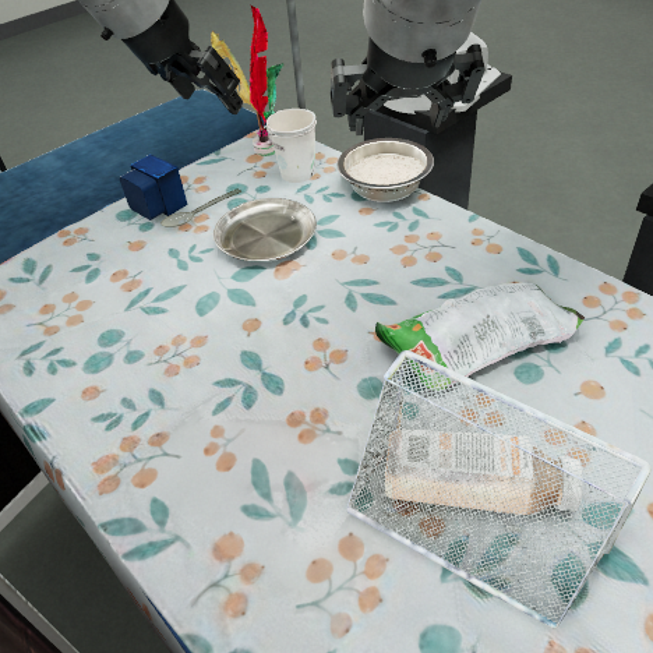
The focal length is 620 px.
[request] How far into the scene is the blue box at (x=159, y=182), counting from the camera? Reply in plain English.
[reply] Close to 33.2in.
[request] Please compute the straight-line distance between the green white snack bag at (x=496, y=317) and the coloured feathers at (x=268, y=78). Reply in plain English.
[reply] Looks like 20.0in.
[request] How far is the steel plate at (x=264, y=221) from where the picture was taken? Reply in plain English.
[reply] About 33.6in from the camera.
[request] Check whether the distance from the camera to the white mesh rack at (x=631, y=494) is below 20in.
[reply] Yep
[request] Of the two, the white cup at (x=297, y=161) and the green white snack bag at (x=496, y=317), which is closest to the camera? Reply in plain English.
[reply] The green white snack bag.
